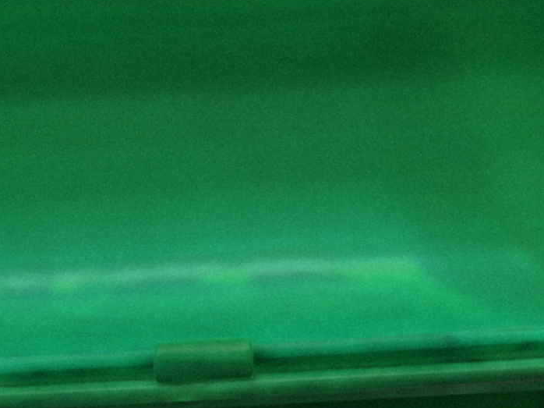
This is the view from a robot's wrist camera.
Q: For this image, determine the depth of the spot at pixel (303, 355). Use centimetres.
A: Around 7 centimeters.
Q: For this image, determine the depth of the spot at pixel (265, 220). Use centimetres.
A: Around 11 centimeters.
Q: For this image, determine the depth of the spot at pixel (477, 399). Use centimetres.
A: Around 13 centimeters.
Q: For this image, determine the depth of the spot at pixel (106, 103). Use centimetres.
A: Around 11 centimeters.
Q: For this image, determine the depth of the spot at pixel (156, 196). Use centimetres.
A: Around 11 centimeters.
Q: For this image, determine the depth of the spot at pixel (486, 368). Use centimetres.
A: Around 7 centimeters.
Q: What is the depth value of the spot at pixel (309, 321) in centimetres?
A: Around 9 centimeters.
